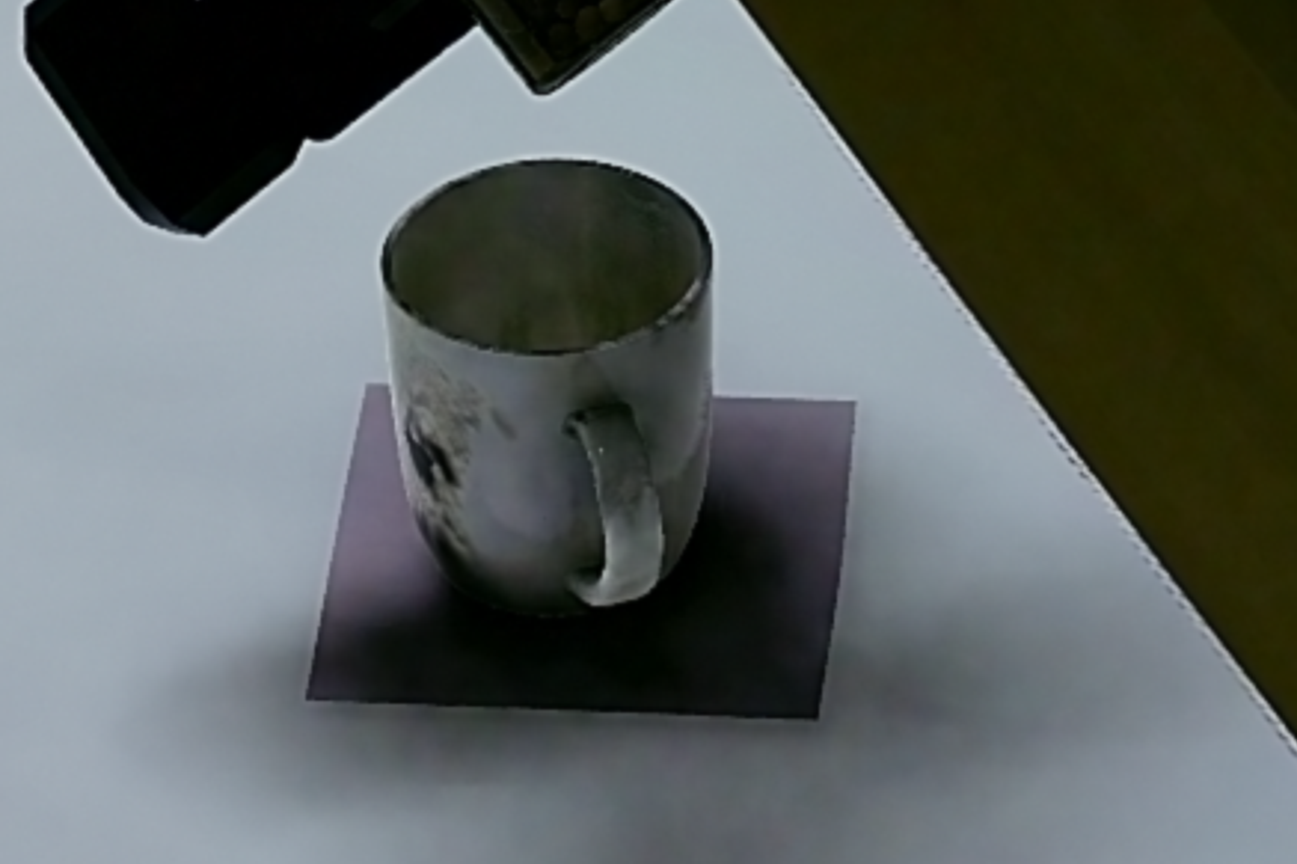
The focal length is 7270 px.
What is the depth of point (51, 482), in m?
1.746
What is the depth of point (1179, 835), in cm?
163.7
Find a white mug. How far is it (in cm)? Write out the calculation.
Location: (535, 322)
Endpoints: (539, 161), (568, 614)
Size in pixels = sqrt((568 - 539)^2 + (614 - 161)^2) = 454 px
Actual size: about 10.6 cm
Distance from the camera = focal length * actual size / size in pixels = 7270 * 10.6 / 454 = 169.7 cm
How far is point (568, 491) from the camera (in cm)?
166.5
